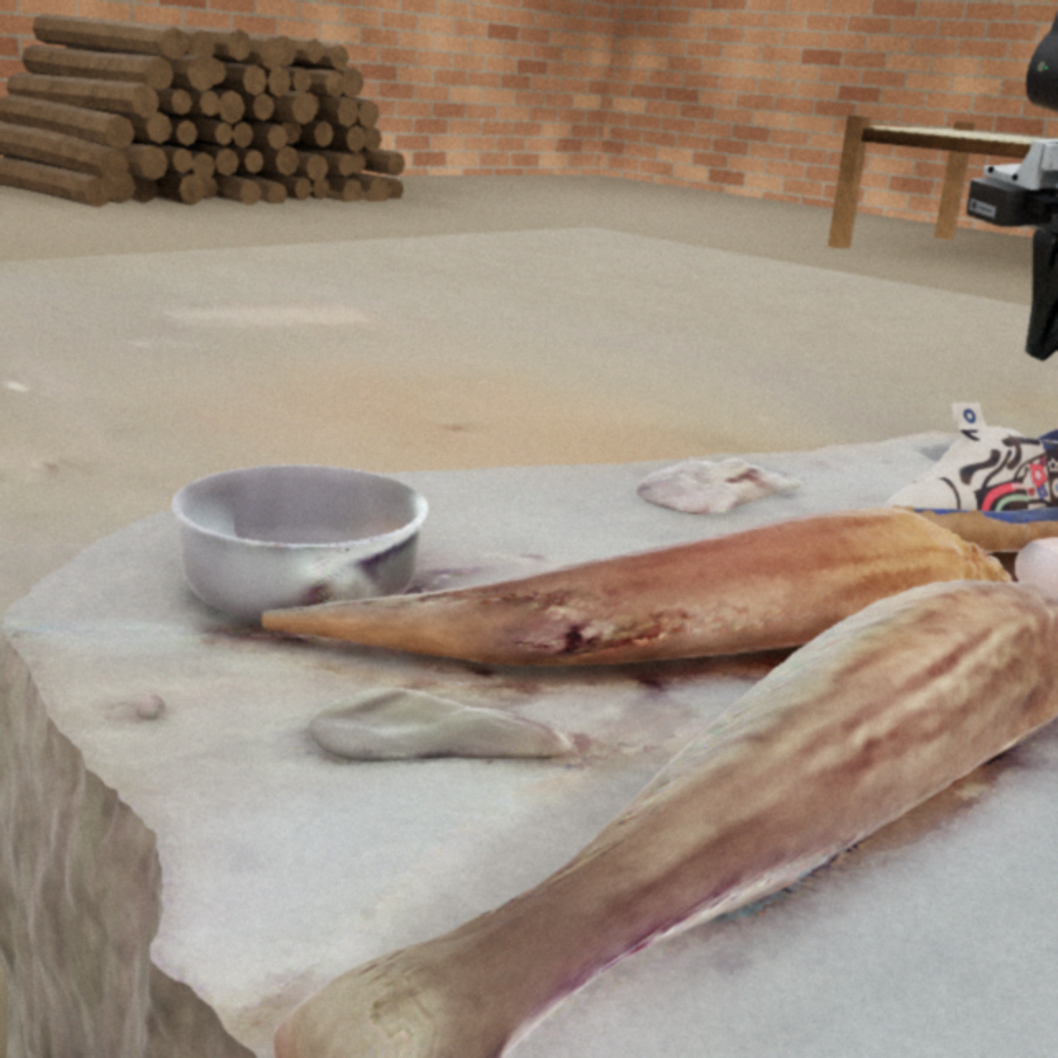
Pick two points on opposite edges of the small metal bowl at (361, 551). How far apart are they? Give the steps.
True size ≈ 13.2 cm
Opposite edges: (180, 555), (426, 515)
Size in the image = √((426 − 180)² + (555 − 515)²) = 249 px
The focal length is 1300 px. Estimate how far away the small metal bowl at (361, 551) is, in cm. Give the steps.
Distance = focal length × true size / size in the image = 1300 × 13.2 / 249 = 68.9 cm
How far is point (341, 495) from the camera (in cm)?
78.5
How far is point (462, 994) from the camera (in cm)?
35.6
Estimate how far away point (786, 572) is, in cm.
65.8
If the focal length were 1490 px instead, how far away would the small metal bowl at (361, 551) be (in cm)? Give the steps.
Distance = focal length × true size / size in the image = 1490 × 13.2 / 249 = 79.0 cm
